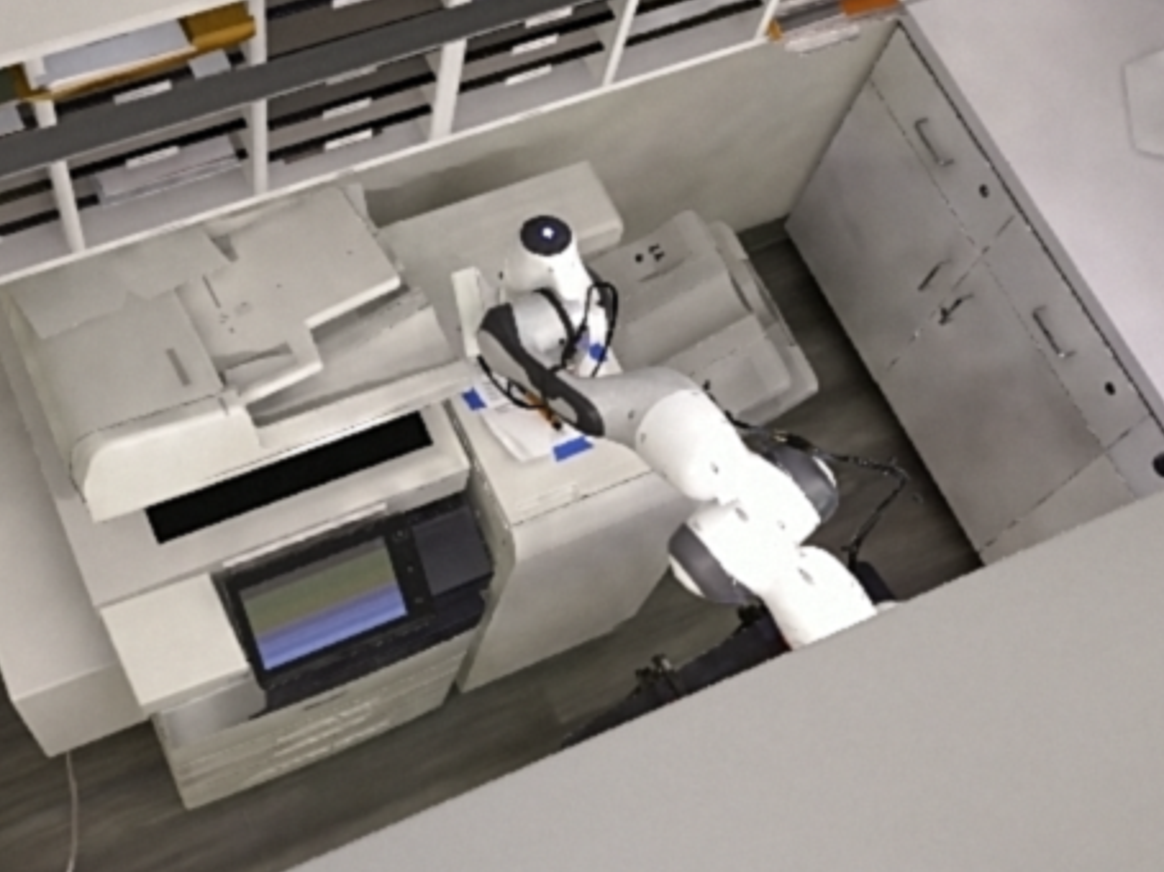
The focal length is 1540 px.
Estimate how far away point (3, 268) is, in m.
1.913
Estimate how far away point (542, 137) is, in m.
2.814
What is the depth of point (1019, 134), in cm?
284.9
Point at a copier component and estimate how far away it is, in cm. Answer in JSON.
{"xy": [298, 293], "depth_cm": 213.8}
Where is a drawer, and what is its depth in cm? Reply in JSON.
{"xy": [898, 65], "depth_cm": 301.7}
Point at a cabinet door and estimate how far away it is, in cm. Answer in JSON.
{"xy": [873, 198], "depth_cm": 325.8}
